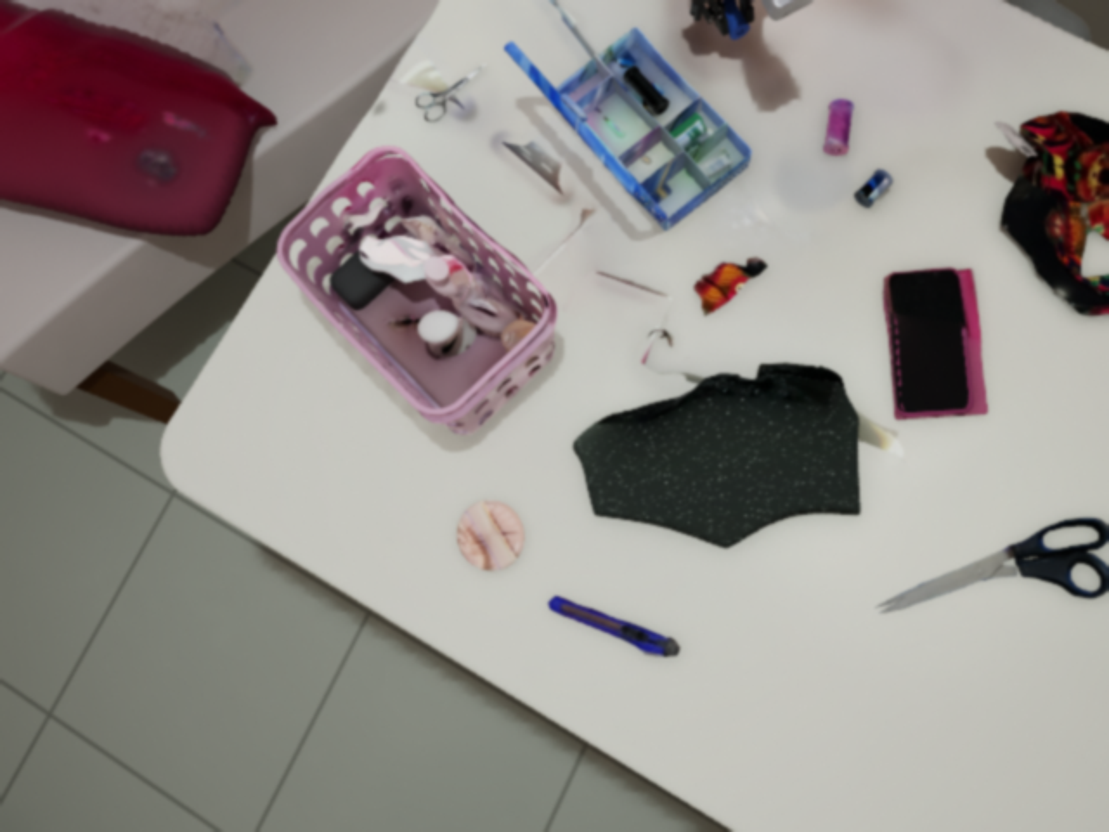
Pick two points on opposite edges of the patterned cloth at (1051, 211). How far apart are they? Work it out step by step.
True span ≈ 18.2 cm
Edges: (1051, 114), (1051, 287)
Span in the image = 287 - 114 = 173 px
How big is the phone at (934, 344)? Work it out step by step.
True span ≈ 15.2 cm
Edges: (927, 268), (941, 417)
Span in the image = sqrt((941 - 927)^2 + (417 - 268)^2) = 150 px
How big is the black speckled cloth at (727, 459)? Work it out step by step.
True span ≈ 26.7 cm
Edges: (589, 496), (859, 425)
Span in the image = sqrt((859 - 589)^2 + (496 - 425)^2) = 279 px
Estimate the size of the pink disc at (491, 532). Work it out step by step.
True span ≈ 7.0 cm
Edges: (491, 499), (491, 570)
Span in the image = 570 - 499 = 71 px
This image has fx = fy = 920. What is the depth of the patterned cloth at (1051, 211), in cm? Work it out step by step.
Depth = focal length * true span / span in the image = 920 * 18.2 / 173 = 96.8 cm
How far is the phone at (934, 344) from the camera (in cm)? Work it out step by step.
Depth = focal length * true span / span in the image = 920 * 15.2 / 150 = 93.2 cm
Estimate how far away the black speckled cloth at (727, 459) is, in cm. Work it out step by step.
Depth = focal length * true span / span in the image = 920 * 26.7 / 279 = 88.0 cm
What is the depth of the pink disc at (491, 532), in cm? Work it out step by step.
Depth = focal length * true span / span in the image = 920 * 7.0 / 71 = 90.7 cm
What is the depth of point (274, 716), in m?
1.659
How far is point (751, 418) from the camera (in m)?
0.866
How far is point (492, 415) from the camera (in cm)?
93.8
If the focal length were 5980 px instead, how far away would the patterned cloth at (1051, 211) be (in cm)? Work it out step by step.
Depth = focal length * true span / span in the image = 5980 * 18.2 / 173 = 629.1 cm
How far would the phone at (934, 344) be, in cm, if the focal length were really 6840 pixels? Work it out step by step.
Depth = focal length * true span / span in the image = 6840 * 15.2 / 150 = 693.1 cm
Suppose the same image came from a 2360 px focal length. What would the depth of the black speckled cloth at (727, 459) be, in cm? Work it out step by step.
Depth = focal length * true span / span in the image = 2360 * 26.7 / 279 = 225.8 cm
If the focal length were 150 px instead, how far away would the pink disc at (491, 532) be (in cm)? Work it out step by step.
Depth = focal length * true span / span in the image = 150 * 7.0 / 71 = 14.8 cm
